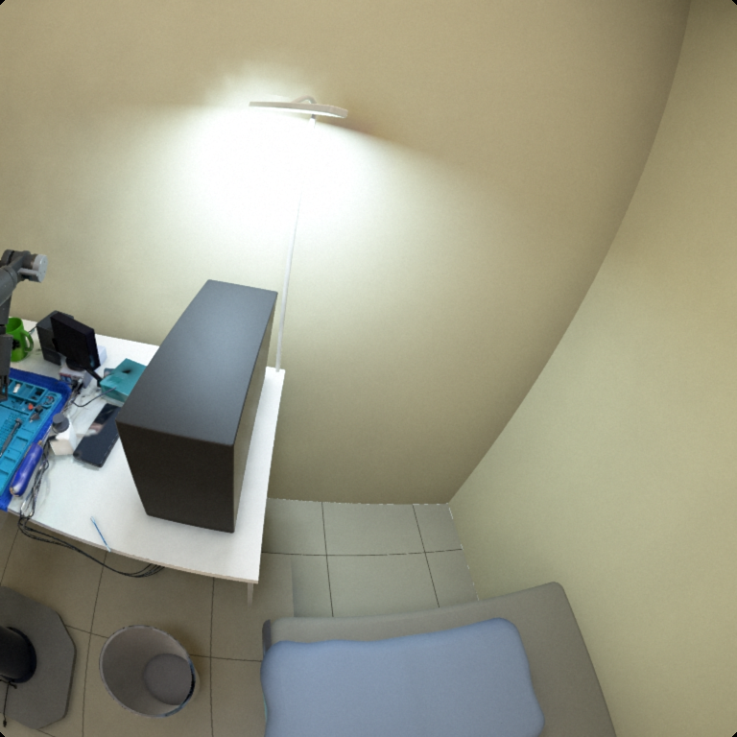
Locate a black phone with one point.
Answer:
(100, 443)

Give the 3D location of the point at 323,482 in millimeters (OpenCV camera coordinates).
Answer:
(-187, 477, 1438)

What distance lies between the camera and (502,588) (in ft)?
3.87

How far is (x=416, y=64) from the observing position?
0.59 meters

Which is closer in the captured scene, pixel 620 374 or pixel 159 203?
pixel 159 203

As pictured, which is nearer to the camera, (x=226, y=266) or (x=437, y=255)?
(x=226, y=266)

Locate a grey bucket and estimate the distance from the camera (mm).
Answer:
[146,685], 666 mm

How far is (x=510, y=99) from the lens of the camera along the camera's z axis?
655 mm

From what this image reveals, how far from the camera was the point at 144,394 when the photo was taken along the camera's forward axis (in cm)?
42.9

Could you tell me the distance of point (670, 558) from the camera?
0.59 metres

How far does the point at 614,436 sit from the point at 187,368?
3.583 ft

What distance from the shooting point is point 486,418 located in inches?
52.83

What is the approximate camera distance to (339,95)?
626 millimetres

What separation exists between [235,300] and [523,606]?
1093 millimetres

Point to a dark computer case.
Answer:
(185,420)

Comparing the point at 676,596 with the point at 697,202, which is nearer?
the point at 676,596

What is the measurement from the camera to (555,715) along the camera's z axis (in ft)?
1.68

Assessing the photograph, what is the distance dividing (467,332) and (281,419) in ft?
2.22

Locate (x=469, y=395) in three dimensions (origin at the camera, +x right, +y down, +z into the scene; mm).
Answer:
(364, 98, 1247)

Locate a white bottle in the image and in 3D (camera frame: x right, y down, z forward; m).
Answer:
[67, 441], at (-0.591, 0.144, 0.516)

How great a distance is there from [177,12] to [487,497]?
1.92 m
